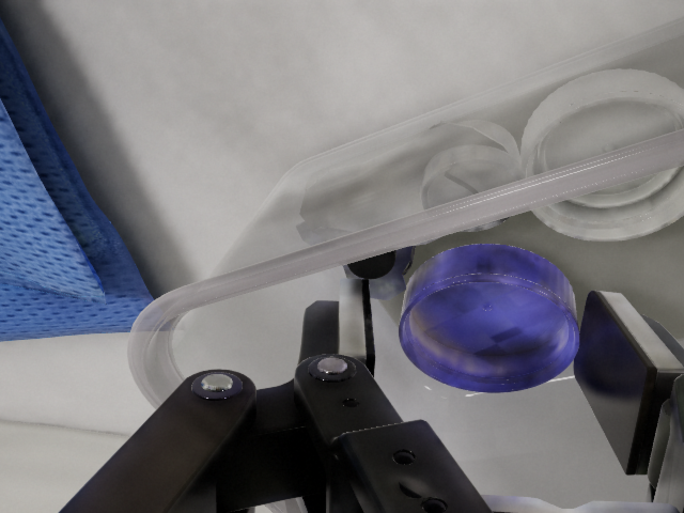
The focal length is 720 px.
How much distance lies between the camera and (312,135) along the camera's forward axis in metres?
0.149

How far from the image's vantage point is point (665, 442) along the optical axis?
0.391ft

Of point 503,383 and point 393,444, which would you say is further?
point 503,383

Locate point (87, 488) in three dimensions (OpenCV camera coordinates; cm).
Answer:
(-3.1, 2.8, 8.9)

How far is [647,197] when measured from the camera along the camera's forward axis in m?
0.138

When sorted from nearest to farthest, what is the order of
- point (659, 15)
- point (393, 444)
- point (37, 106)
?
1. point (393, 444)
2. point (659, 15)
3. point (37, 106)

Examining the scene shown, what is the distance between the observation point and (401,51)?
13.3 cm

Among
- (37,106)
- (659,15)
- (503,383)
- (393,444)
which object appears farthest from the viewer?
(503,383)

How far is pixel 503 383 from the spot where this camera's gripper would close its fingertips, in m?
0.022

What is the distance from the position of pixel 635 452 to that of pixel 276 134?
0.092 m

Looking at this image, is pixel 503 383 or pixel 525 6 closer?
pixel 525 6

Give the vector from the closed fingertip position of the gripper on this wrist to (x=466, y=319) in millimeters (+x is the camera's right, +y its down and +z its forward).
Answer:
(1, 1, 9)

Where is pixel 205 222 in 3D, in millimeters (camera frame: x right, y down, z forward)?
(-32, -8, 172)

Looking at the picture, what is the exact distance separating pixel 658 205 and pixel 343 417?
75mm

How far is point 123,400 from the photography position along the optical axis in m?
0.235

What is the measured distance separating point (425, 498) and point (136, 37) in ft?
0.337

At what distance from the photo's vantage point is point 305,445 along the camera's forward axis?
11.3 centimetres

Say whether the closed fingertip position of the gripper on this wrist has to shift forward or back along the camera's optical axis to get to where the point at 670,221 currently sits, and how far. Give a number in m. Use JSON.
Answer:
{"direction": "back", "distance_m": 0.032}

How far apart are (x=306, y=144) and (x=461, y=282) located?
0.142ft

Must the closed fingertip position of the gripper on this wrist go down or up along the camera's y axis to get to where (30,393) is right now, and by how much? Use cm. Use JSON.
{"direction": "down", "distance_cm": 3.2}

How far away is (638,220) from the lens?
13.9 cm

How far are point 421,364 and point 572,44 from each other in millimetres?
82

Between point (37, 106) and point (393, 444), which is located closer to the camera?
point (393, 444)

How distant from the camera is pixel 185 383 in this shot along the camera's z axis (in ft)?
0.366

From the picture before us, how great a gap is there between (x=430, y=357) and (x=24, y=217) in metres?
0.098

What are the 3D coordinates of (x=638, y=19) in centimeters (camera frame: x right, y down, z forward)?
(5.0, -4.0, 12.2)

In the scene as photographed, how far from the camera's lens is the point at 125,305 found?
0.622 ft
